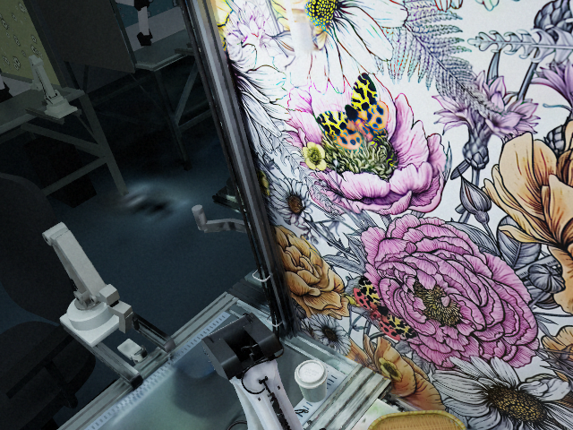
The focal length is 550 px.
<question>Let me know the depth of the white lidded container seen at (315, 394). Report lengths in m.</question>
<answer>around 1.19 m</answer>
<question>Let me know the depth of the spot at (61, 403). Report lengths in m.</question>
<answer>around 1.81 m</answer>
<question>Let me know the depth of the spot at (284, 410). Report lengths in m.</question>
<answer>around 0.79 m</answer>
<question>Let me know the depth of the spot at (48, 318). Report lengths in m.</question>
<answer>around 1.98 m</answer>
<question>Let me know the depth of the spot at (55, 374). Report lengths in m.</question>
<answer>around 1.70 m</answer>
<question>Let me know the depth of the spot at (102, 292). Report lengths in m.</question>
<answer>around 1.32 m</answer>
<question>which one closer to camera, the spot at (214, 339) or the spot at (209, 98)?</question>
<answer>the spot at (214, 339)</answer>
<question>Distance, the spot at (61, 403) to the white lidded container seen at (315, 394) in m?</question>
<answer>around 1.04 m</answer>
